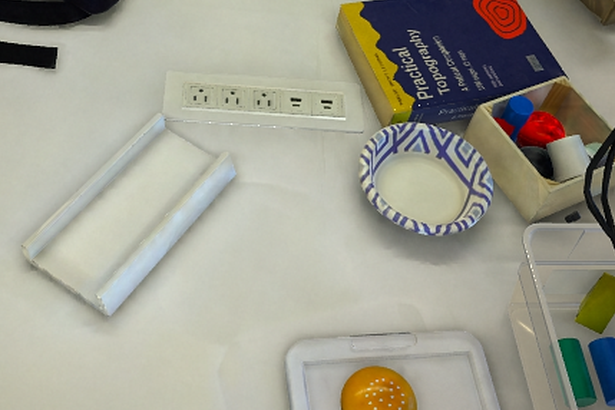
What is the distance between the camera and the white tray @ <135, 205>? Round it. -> 83 centimeters.
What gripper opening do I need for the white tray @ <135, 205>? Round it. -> 11 centimeters.
